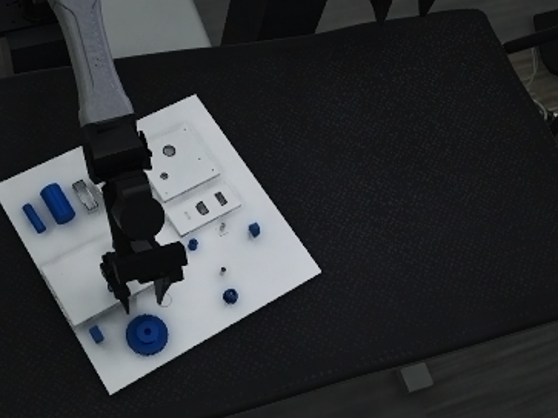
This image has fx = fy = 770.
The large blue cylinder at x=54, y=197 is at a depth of 115.7 cm.
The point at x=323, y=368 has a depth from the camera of 116.6 cm.
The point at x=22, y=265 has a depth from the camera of 113.8 cm.
